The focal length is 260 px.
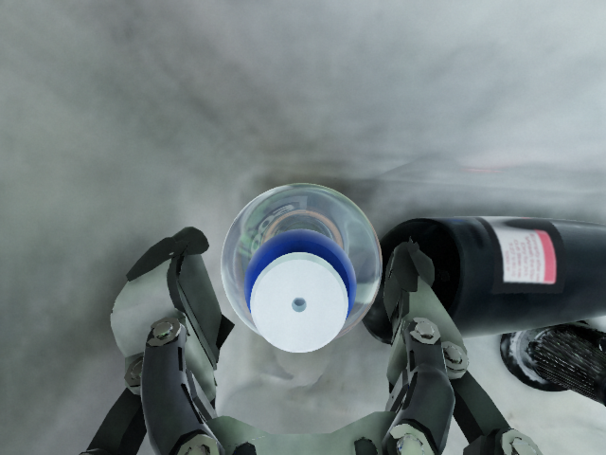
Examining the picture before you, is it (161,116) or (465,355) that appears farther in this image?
(161,116)

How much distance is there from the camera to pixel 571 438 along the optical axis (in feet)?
0.792

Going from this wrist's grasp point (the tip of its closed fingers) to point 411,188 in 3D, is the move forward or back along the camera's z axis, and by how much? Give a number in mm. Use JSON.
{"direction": "forward", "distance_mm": 118}

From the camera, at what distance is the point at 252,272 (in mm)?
54

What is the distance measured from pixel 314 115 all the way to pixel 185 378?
0.373 ft

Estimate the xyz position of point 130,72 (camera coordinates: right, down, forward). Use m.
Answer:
(-0.057, -0.051, 0.088)

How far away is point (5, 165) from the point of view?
0.062 metres

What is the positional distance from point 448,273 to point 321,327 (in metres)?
0.268

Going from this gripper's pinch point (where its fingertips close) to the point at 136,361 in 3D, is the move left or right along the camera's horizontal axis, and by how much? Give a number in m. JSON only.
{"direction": "left", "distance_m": 0.049}

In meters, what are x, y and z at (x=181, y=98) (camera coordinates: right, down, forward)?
(-0.050, -0.054, 0.110)

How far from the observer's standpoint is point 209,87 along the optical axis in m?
0.107

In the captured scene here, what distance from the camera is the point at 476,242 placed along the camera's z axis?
0.169 meters

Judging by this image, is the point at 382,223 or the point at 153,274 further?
the point at 382,223

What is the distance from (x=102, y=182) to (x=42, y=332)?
0.048 metres

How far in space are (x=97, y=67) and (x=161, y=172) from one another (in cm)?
4.8

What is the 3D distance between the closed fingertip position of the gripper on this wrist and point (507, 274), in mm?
136

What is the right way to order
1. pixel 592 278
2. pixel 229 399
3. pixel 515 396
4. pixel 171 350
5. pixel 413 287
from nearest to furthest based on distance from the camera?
pixel 171 350
pixel 413 287
pixel 592 278
pixel 229 399
pixel 515 396

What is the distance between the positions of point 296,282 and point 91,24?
0.289 feet

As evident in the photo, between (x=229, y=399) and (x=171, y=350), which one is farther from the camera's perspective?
(x=229, y=399)

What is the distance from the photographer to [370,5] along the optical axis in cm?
6.6

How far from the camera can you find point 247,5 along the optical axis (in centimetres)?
6.8

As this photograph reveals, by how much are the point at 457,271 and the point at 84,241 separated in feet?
0.962

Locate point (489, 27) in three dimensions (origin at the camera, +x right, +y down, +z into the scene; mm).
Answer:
(50, -53, 71)

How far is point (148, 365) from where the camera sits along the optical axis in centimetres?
6.5

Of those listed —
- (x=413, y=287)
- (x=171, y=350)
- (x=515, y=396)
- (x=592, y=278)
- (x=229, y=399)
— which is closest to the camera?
(x=171, y=350)

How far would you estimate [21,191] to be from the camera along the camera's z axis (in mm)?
66

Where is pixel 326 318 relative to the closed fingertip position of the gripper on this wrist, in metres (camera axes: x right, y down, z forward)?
(0.005, 0.003, -0.090)
